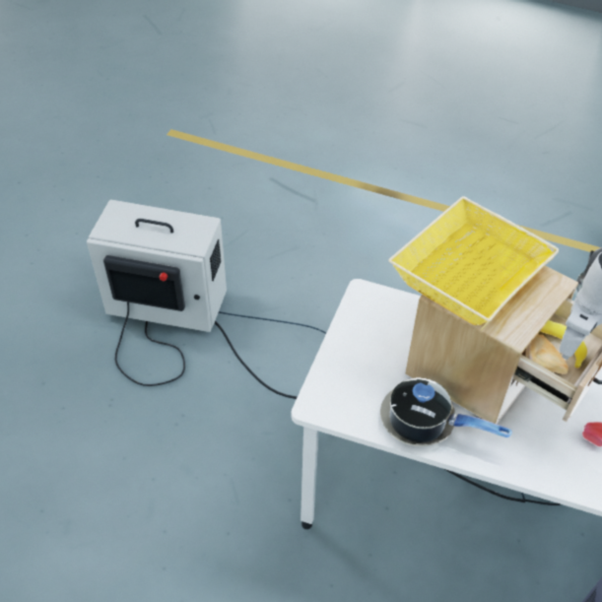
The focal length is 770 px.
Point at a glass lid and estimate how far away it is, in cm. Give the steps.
Position in the image: (413, 402)
Endpoints: (390, 402), (451, 402)
Span in the image = 451 - 390 = 61 px
True span ≈ 17.1 cm
Depth = focal length × true span / span in the image = 770 × 17.1 / 61 = 215.9 cm
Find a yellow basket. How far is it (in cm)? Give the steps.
Position in the image: (519, 262)
Endpoints: (435, 219), (513, 296)
Span in the image = √((513 - 435)² + (296 - 219)²) = 110 px
True span ≈ 31.4 cm
Depth = focal length × true span / span in the image = 770 × 31.4 / 110 = 219.8 cm
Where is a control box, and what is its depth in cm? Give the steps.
Position in the image: (190, 273)
Endpoints: (101, 295), (226, 284)
Span in the image = √((226 - 101)² + (295 - 284)²) = 125 px
True span ≈ 51.7 cm
Depth = focal length × true span / span in the image = 770 × 51.7 / 125 = 318.5 cm
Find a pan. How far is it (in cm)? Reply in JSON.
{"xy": [466, 420], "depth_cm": 213.2}
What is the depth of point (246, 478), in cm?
291.9
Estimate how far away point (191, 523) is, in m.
2.786
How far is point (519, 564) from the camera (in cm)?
280.8
